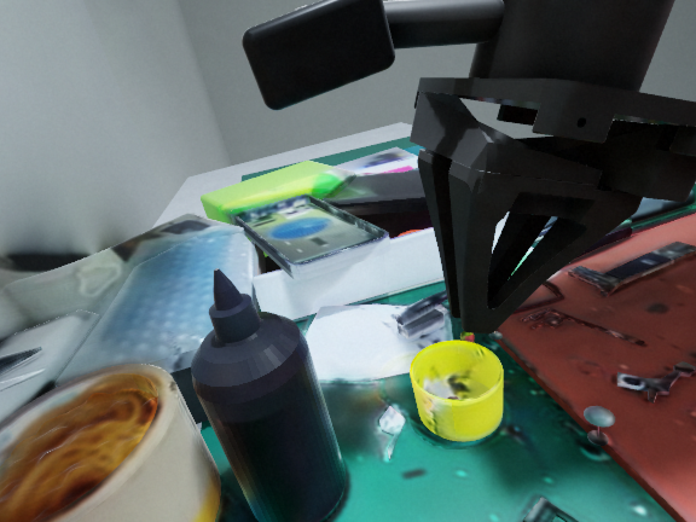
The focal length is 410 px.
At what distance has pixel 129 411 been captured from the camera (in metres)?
0.17

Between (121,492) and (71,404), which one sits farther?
(71,404)

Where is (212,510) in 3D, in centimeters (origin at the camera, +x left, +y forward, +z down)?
(5.7, 16.8, 10.4)

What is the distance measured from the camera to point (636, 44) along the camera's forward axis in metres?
0.13

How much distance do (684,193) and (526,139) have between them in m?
0.07

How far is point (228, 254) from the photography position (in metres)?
0.31

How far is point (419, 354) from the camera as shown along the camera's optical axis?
201 mm

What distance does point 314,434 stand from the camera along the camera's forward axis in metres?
0.15

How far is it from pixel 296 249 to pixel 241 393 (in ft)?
0.58

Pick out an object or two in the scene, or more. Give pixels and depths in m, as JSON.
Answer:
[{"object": "green box", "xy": [245, 196], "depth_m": 0.423}, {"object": "small yellow container", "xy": [483, 396], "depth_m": 0.170}, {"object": "black bottle", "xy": [241, 398], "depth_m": 0.128}, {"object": "phone housing", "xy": [308, 237], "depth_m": 0.314}]

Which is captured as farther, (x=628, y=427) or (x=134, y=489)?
(x=628, y=427)

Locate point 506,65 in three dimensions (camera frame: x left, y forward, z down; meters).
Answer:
(-0.052, 0.136, -0.064)

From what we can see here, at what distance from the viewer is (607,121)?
109 mm

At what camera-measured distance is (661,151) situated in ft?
0.41

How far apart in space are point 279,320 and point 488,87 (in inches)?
4.12

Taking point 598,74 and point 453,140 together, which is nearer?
point 598,74

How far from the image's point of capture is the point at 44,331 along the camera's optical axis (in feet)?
0.80

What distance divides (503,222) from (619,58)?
0.605 feet
